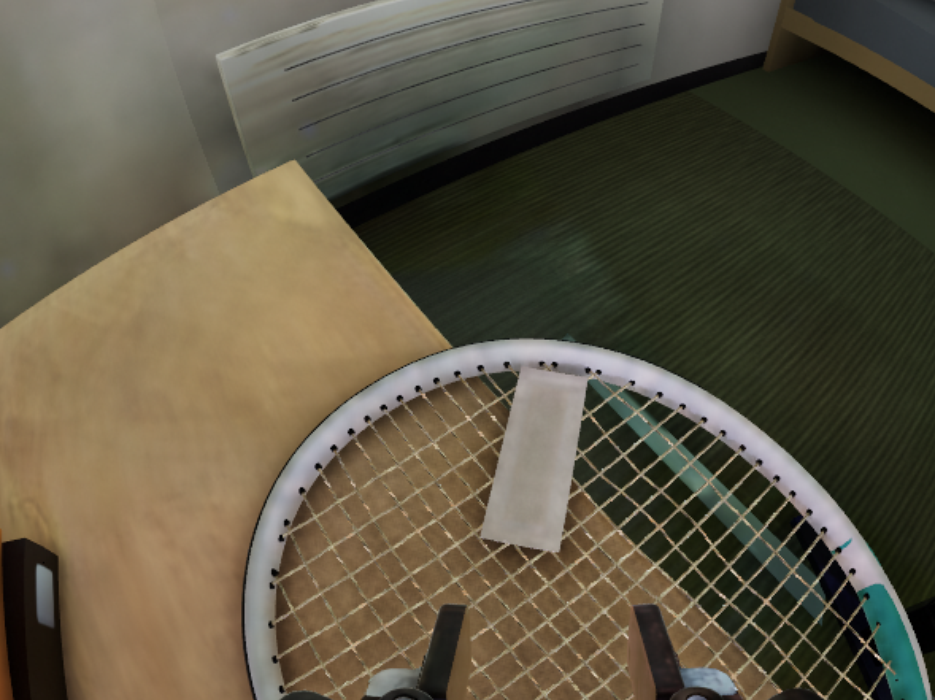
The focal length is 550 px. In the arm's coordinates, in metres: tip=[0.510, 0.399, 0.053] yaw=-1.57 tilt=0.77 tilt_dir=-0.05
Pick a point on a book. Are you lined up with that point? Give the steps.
Book: at (30, 638)
Going straight down, the gripper lands at: (536, 655)
Error right in the picture: about -0.250 m
Error up in the picture: about -0.043 m (measured parallel to the ground, though from here the point appears above the landing spot)
Picture right, in the arm's axes = (cos(yaw), sin(yaw)) = (cos(-1.57), sin(-1.57)) = (0.001, -1.000)
Picture up, in the arm's axes = (-sin(yaw), cos(yaw)) = (1.000, 0.001)
Move = error right * picture right + error up * picture up = -0.250 * (0.001, -1.000) + (-0.043) * (1.000, 0.001) = (-0.043, 0.250) m
Goal = tip + move = (0.510, 0.399) + (-0.043, 0.250) = (0.467, 0.649) m
Length of the move = sqrt((-0.043)^2 + 0.250^2) = 0.254 m
Lined up (within 0.02 m)? 0.254 >= 0.02, so no
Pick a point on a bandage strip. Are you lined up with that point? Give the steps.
Bandage strip: at (527, 486)
Going straight down, the gripper lands at: (536, 655)
Error right in the picture: about -0.005 m
Error up in the picture: about 0.077 m
Picture right, in the arm's axes = (cos(yaw), sin(yaw)) = (cos(-1.57), sin(-1.57)) = (0.001, -1.000)
Picture up, in the arm's axes = (-sin(yaw), cos(yaw)) = (1.000, 0.001)
Move = error right * picture right + error up * picture up = -0.005 * (0.001, -1.000) + 0.077 * (1.000, 0.001) = (0.077, 0.005) m
Goal = tip + move = (0.510, 0.399) + (0.077, 0.005) = (0.587, 0.404) m
Length of the move = sqrt(0.077^2 + 0.005^2) = 0.077 m
Lined up (within 0.02 m)? 0.077 >= 0.02, so no
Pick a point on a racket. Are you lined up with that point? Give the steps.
Racket: at (775, 459)
Going straight down, the gripper lands at: (536, 655)
Error right in the picture: about 0.117 m
Error up in the picture: about 0.086 m
Picture right, in the arm's axes = (cos(yaw), sin(yaw)) = (cos(-1.57), sin(-1.57)) = (0.001, -1.000)
Picture up, in the arm's axes = (-sin(yaw), cos(yaw)) = (1.000, 0.001)
Move = error right * picture right + error up * picture up = 0.117 * (0.001, -1.000) + 0.086 * (1.000, 0.001) = (0.086, -0.117) m
Goal = tip + move = (0.510, 0.399) + (0.086, -0.117) = (0.596, 0.282) m
Length of the move = sqrt(0.086^2 + (-0.117)^2) = 0.145 m
Lined up (within 0.02 m)? 0.145 >= 0.02, so no
